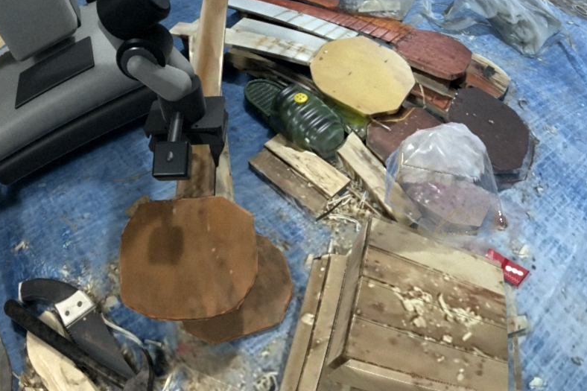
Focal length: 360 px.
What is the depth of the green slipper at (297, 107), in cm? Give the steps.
Real span ≈ 10.3 cm
Edge pixels: (281, 133), (309, 91)
Span in the image = √((309 − 281)² + (133 − 91)²) = 50 px
Depth = focal length × real span ÷ span in the image = 360 × 10.3 ÷ 50 = 74.2 cm
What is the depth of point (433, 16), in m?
0.908
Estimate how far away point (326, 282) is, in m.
0.511
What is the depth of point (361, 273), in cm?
43.6
